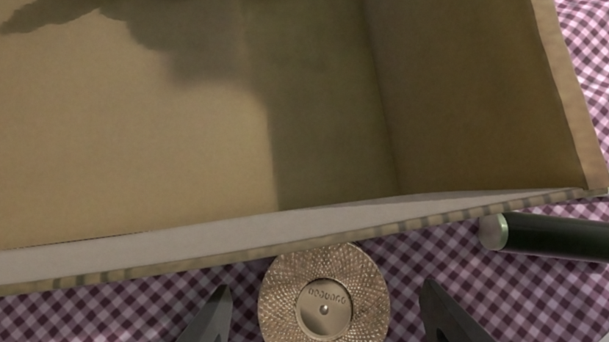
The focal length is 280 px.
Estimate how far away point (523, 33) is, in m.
0.062
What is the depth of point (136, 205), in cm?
15.6
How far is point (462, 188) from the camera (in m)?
0.094
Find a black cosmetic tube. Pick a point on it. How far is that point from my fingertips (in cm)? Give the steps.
Where the fingertips would meet: pixel (325, 290), depth ≈ 10.7 cm
Black cosmetic tube: pixel (513, 238), depth ≈ 13.5 cm
Forward = object depth - fingertip depth = 13.5 - 10.7 = 2.8 cm
Right of the fingertips ≈ 9.3 cm
Down from the fingertips ≈ -1.1 cm
Straight-line distance = sqrt(forward^2 + right^2 + down^2) = sqrt(2.8^2 + 9.3^2 + (-1.1)^2) = 9.8 cm
